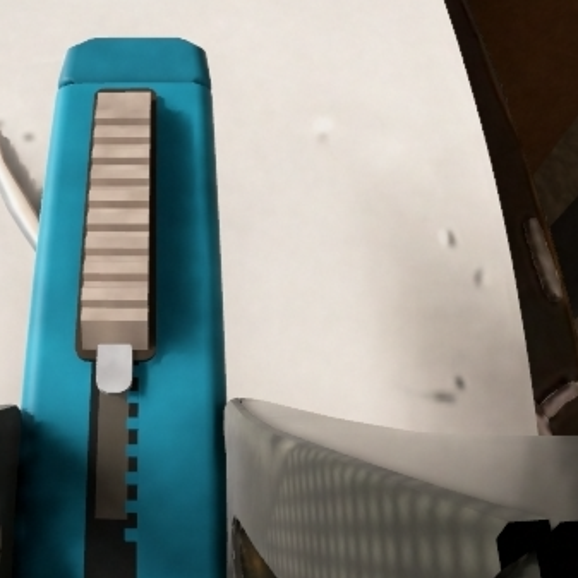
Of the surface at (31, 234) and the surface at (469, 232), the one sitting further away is the surface at (469, 232).
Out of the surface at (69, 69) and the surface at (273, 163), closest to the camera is the surface at (69, 69).
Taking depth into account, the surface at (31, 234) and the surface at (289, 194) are 53 mm apart.
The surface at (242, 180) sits 136 mm from the camera.
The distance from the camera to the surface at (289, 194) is 137 mm.
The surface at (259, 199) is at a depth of 135 mm.
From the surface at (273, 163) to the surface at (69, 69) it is 57 mm.
